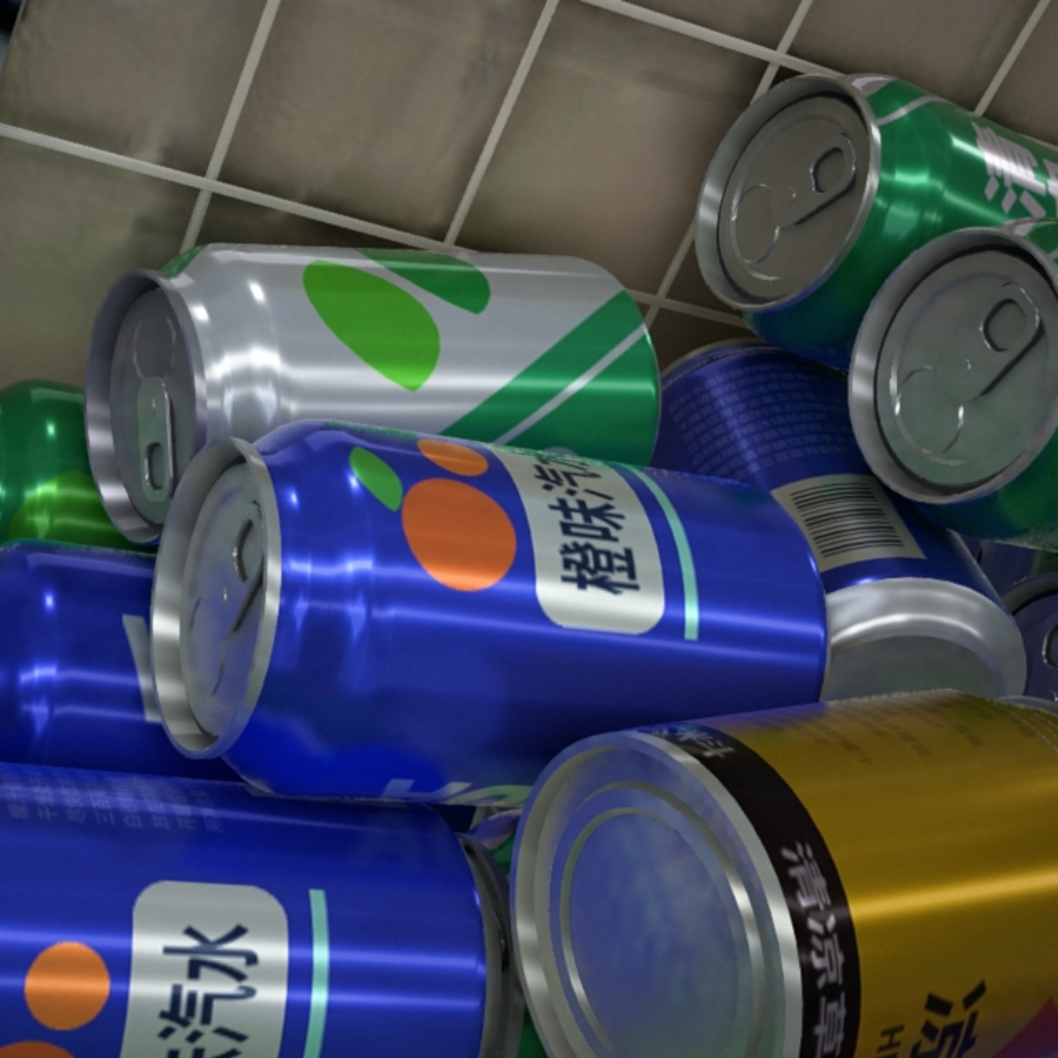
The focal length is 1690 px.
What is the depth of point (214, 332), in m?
0.320
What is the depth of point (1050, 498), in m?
0.324
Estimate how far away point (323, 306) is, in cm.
32.7
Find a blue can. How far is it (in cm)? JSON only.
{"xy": [331, 576], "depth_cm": 26.7}
